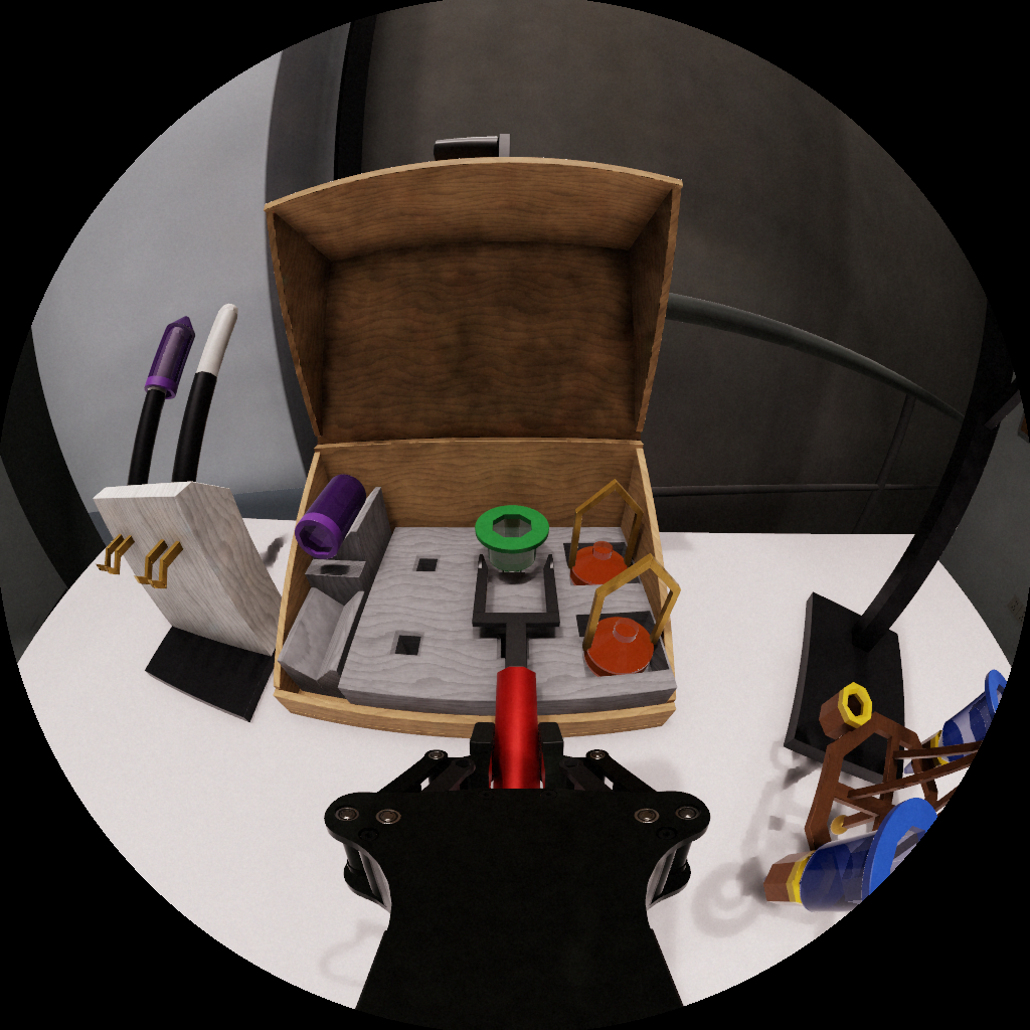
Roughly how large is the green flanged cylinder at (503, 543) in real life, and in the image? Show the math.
True size ≈ 4.2 cm
Opposite edges: (492, 564), (524, 507)
Size in pixels = sqrt((524 - 492)^2 + (564 - 507)^2) = 65 px
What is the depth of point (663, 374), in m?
0.592
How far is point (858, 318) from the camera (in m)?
0.497
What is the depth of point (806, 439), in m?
0.691
